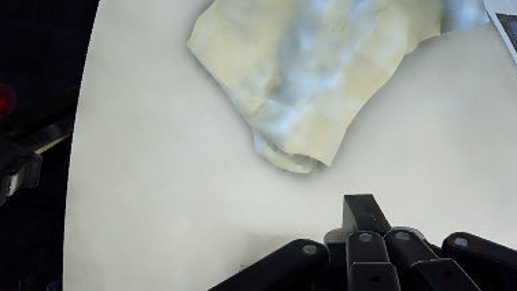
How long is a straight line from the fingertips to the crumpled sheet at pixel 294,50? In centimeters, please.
12.8

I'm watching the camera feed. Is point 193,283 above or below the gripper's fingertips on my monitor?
below

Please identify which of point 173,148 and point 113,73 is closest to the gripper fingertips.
point 173,148

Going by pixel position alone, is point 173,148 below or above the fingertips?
above

